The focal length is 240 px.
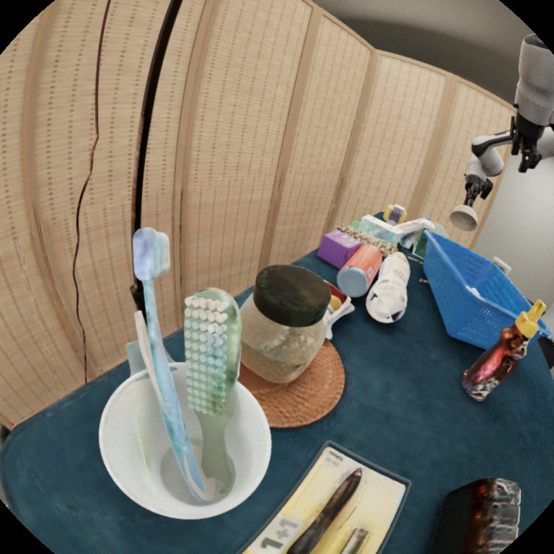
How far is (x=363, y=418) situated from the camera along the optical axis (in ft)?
0.70

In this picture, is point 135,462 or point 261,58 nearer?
point 135,462

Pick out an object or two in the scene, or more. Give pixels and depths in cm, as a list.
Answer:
- flat rectangular package (337, 484): 14.4 cm
- black pole (160, 51): 20.6 cm
- green brush (213, 327): 10.7 cm
- blue basket (449, 275): 38.3 cm

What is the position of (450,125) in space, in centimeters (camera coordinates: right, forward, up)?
(101.2, 97.9, 88.1)

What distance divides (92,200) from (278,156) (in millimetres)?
802

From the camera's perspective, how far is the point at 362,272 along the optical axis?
0.36 meters

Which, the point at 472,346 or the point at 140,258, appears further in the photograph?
the point at 472,346

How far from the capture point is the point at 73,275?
1.184 feet

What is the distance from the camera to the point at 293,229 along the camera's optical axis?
137.4 cm

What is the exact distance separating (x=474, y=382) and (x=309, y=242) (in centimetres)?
135.7

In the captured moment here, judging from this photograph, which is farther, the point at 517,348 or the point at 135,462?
the point at 517,348

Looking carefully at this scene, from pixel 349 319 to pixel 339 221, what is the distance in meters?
1.30

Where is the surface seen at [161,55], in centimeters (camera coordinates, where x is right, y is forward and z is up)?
(-16.0, 21.1, 30.6)

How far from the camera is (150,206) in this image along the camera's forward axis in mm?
728

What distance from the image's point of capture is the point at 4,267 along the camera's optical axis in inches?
14.46

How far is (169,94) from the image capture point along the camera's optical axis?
0.56 meters

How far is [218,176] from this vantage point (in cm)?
88.1

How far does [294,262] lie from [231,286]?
848 millimetres
